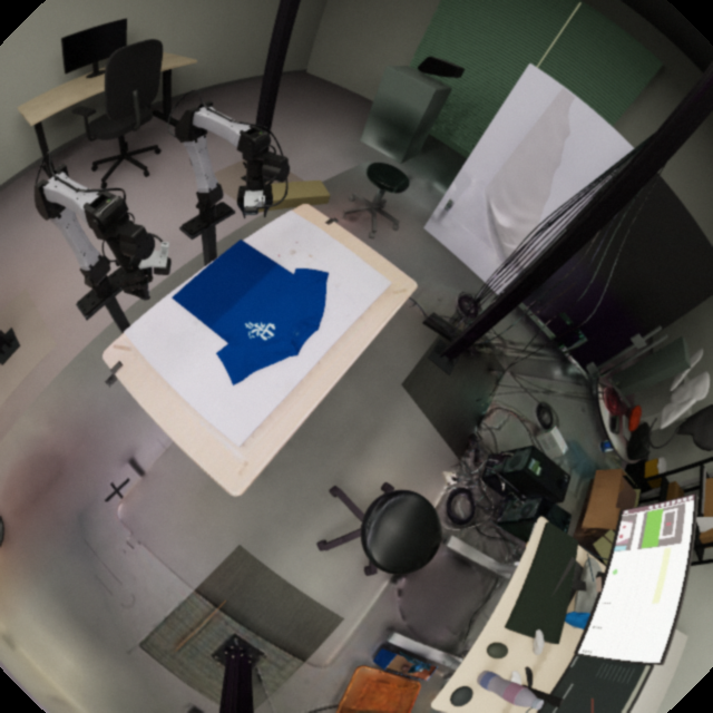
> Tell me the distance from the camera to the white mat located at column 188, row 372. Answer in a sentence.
The camera sees the white mat located at column 188, row 372 at a depth of 82.4 cm.
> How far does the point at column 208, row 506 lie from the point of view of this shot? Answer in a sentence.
The point at column 208, row 506 appears at a camera distance of 124.0 cm.
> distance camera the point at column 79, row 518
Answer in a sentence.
The point at column 79, row 518 sits 98.4 cm from the camera.
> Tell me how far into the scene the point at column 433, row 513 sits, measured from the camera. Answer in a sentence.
The camera is separated from the point at column 433, row 513 by 109.7 cm.
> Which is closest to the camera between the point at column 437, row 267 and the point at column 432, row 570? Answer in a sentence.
Between the point at column 437, row 267 and the point at column 432, row 570, the one more in the foreground is the point at column 432, row 570.
